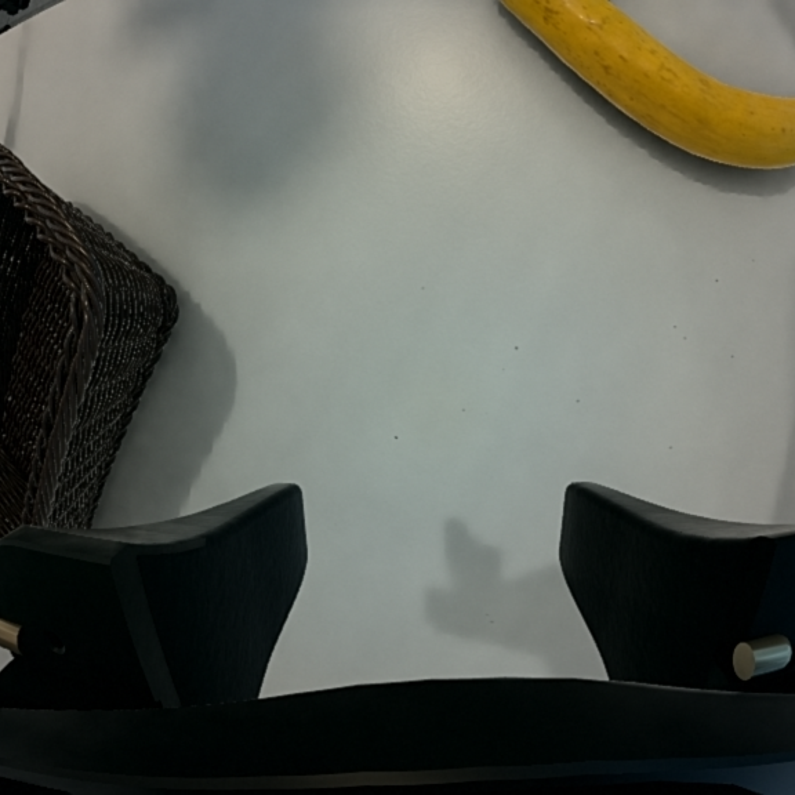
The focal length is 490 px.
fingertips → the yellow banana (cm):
18.7
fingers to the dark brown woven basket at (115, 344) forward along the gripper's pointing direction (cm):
9.1
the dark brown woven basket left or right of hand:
left
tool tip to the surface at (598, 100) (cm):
19.9
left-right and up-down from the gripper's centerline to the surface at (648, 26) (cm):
10.5 right; 19.5 up
